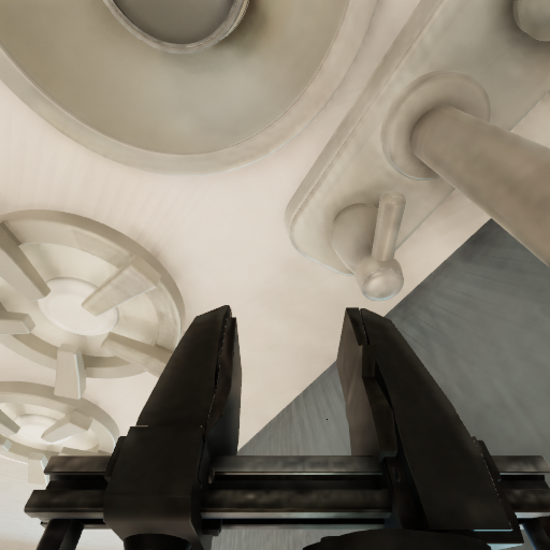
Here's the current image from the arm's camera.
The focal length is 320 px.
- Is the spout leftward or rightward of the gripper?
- right
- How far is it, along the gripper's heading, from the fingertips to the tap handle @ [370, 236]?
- approximately 0.043 m
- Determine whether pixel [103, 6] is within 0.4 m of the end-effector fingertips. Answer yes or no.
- yes
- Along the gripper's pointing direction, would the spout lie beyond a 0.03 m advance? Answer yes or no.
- no
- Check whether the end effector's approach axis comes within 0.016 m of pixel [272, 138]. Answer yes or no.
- no
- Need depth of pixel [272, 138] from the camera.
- approximately 0.142 m
